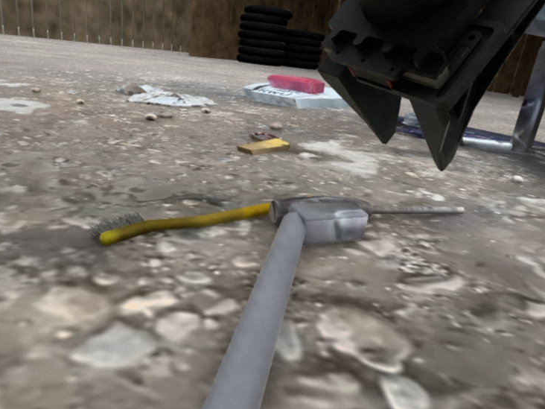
greater camera distance (point x=392, y=106, the small yellow brush at x=141, y=225) ... small yellow brush at x=141, y=225
greater camera distance (the white rag at x=161, y=98, the grey hammer at x=348, y=223) ... white rag
greater camera distance (point x=380, y=102, point x=364, y=37) ... point x=380, y=102
